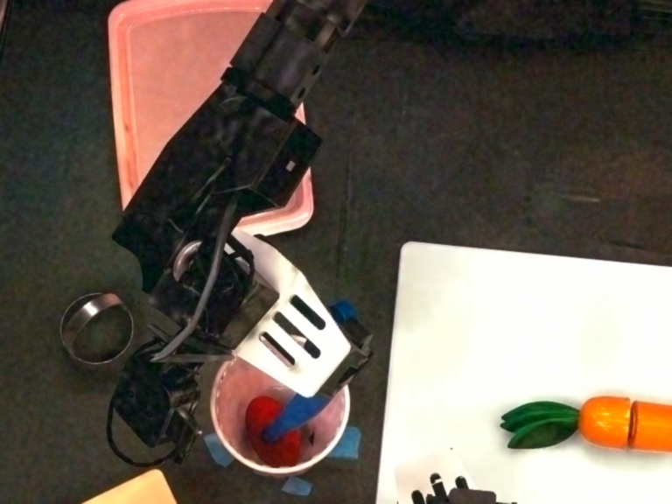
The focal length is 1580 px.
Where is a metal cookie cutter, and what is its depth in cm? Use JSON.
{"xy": [69, 323], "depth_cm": 116.1}
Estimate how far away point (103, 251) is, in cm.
125.4
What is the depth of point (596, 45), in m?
1.30
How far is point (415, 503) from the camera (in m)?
1.05
